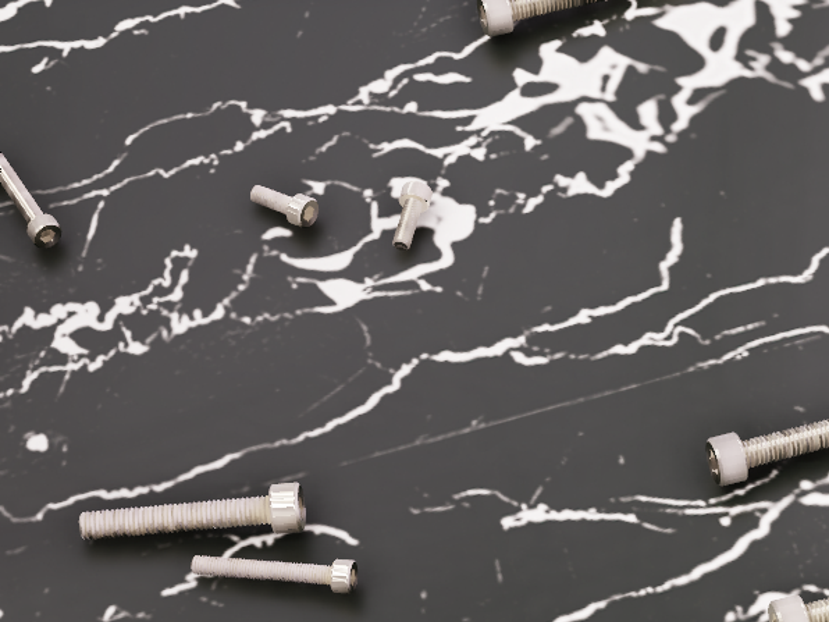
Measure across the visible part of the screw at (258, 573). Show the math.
Physical span ≈ 3.4 cm
Edge pixels: (193, 572), (357, 577)
Span in pixels = √((357 - 193)² + (577 - 572)²) = 164 px
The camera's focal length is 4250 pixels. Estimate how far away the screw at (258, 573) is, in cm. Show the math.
Distance = focal length · physical span / span in pixels = 4250 · 3.4 / 164 = 88.1 cm
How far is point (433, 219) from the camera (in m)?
0.94
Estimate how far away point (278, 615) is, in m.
0.86
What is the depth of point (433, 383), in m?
0.91
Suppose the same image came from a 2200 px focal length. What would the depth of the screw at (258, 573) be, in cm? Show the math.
Distance = focal length · physical span / span in pixels = 2200 · 3.4 / 164 = 45.6 cm
